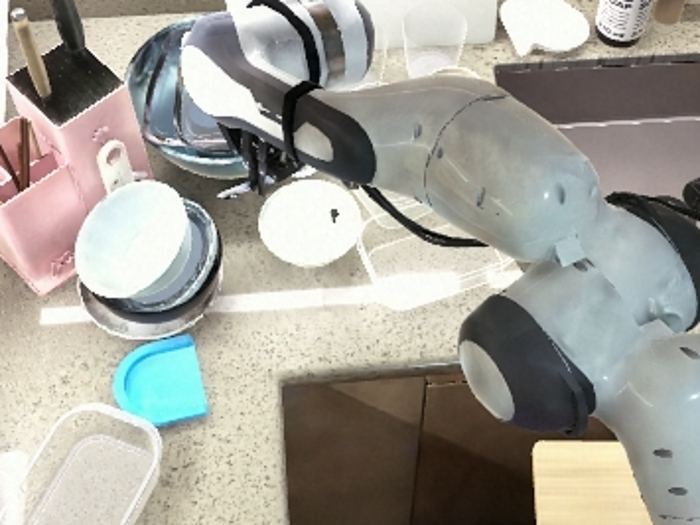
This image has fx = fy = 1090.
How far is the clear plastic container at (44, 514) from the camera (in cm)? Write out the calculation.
Real size ~ 13.1 cm
Edges: (27, 465), (133, 524)
Size in the image = sqrt((133 - 27)**2 + (524 - 465)**2) = 121 px
Distance = focal length * real size / size in the image = 1090 * 13.1 / 121 = 118.0 cm
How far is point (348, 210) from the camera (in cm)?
140.0
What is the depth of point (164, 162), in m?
1.48
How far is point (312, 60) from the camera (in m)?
0.98
